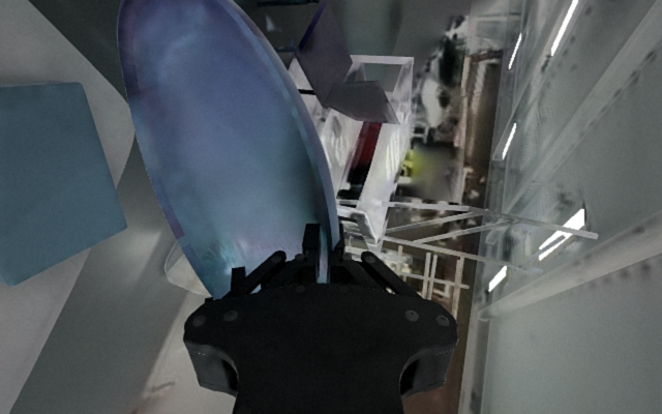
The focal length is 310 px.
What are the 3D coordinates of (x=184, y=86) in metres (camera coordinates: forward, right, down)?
(0.231, -0.110, -0.091)

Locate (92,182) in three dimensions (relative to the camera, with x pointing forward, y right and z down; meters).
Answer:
(0.266, -0.207, -0.021)

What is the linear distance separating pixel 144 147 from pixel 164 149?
0.062ft

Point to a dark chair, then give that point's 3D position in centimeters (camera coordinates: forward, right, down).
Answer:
[354,101], at (157.4, 12.0, -53.9)

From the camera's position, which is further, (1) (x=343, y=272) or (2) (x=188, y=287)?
(2) (x=188, y=287)

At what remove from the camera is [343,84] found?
5.362 ft

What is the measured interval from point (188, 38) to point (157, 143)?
0.13 metres

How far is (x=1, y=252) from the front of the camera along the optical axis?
0.713ft

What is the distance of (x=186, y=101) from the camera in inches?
9.44

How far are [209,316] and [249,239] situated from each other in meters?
0.15

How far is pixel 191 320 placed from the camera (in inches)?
3.93

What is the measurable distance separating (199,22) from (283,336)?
0.18 metres

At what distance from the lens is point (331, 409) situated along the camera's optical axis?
0.08 m

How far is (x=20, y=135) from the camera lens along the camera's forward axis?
0.707 ft

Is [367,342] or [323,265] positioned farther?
[323,265]

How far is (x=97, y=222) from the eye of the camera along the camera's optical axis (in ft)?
0.91

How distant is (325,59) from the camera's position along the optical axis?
150.6 centimetres

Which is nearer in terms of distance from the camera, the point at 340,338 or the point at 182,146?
the point at 340,338
